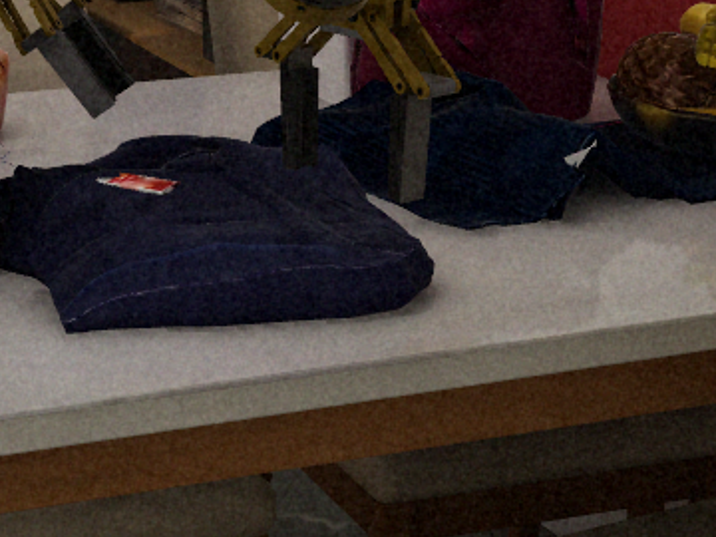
the navy fabric garment at 84,239 camera distance (meters):
1.6
the red packet at 170,185 z distance from camera (meters):
1.7
the surface at 98,474 depth estimate (meters):
1.5
measured depth of the surface at 709,34 (meters):
2.0
the surface at 414,462 z-depth (meters):
2.2
farther of the surface at 112,424 and the surface at 545,30:
surface at 545,30
deeper object, the surface at 8,102 vs the surface at 60,454:
surface at 8,102
true distance the navy fabric garment at 84,239 to the red packet at 170,185 (meters):
0.1
